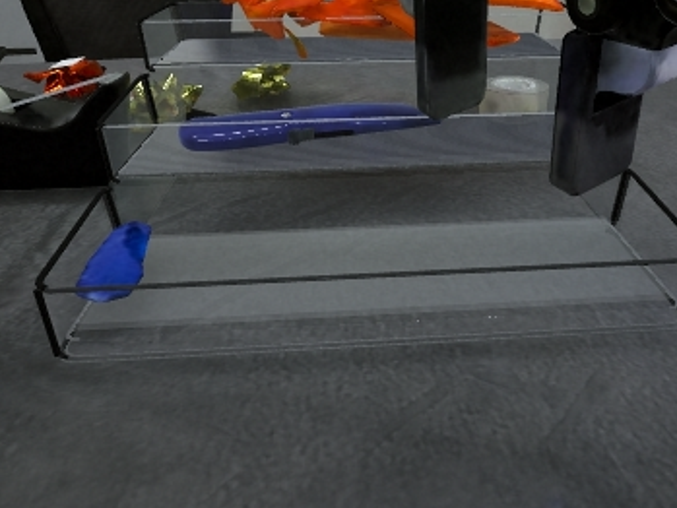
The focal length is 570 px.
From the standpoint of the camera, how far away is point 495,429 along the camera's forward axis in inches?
7.66

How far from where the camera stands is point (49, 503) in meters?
0.186

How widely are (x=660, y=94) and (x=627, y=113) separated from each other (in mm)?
454

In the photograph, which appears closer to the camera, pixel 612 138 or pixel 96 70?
pixel 612 138

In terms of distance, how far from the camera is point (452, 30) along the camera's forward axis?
0.151m

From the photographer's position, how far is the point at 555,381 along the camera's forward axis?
21.0cm

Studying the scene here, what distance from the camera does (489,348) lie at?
0.226 meters

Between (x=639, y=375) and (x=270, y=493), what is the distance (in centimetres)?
13.5

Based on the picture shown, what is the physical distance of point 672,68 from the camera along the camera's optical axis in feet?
0.325

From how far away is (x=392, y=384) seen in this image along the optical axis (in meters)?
0.214

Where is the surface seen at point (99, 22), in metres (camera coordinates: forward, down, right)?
(1.251, -0.512, -0.517)

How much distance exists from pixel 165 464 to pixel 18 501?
0.041m

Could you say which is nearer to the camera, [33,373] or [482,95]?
[482,95]

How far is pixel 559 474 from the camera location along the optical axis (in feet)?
0.586

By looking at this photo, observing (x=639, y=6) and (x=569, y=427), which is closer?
(x=639, y=6)

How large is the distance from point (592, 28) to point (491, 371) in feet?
0.479

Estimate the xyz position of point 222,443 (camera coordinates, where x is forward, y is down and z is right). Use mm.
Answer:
(199, 59, -36)
